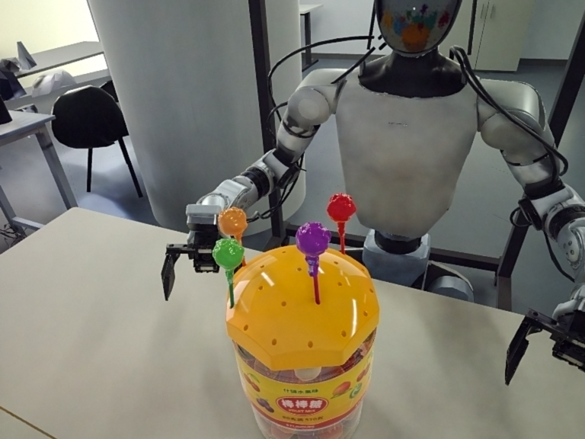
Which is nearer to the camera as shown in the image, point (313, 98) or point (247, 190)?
point (313, 98)

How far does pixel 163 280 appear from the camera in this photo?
52.6cm

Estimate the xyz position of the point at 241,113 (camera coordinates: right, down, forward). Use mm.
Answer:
(-238, -491, 1758)

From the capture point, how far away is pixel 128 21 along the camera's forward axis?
5.061ft

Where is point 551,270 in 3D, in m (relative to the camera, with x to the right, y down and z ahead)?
(1.211, 0.237, 1.781)

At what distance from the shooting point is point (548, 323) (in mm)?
426

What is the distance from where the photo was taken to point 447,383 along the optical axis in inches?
19.44

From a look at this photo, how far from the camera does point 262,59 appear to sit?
4.633 feet

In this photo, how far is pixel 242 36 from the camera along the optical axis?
1.598 m

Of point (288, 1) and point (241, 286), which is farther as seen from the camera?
point (288, 1)

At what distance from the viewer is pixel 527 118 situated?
1.624ft

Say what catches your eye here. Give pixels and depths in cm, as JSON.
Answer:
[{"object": "orange lollipop", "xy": [231, 218], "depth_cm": 35.3}, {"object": "purple lollipop", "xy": [314, 235], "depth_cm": 28.8}, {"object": "green lollipop", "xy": [228, 251], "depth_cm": 31.1}, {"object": "red lollipop", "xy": [341, 215], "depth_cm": 36.1}]

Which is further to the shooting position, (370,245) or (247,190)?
(370,245)

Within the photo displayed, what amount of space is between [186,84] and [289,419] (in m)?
1.559

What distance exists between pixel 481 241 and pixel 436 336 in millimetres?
1626

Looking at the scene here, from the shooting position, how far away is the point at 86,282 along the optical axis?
69.2cm

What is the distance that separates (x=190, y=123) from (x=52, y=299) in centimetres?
122.7

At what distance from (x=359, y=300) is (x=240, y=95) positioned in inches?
60.64
